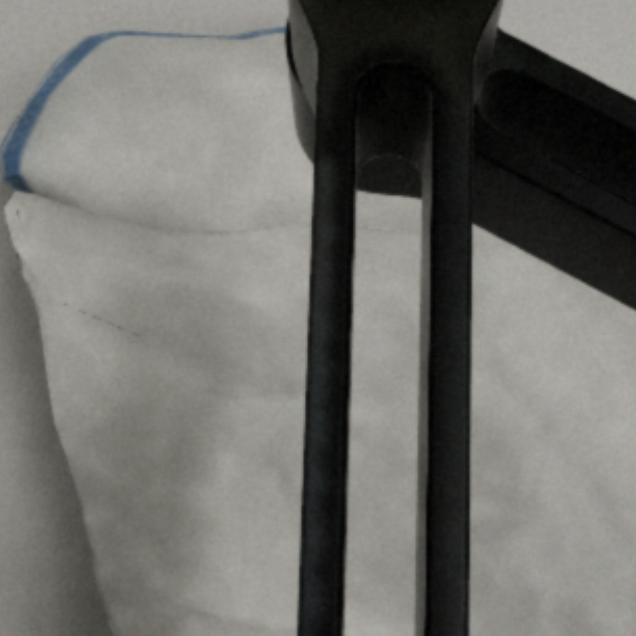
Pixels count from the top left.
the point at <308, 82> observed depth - 0.167 meters.
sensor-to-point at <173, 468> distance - 0.330 meters.
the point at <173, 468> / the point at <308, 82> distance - 0.179 meters.
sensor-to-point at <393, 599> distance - 0.328 meters.
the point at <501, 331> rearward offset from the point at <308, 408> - 0.178 meters.
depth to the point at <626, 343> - 0.315 meters.
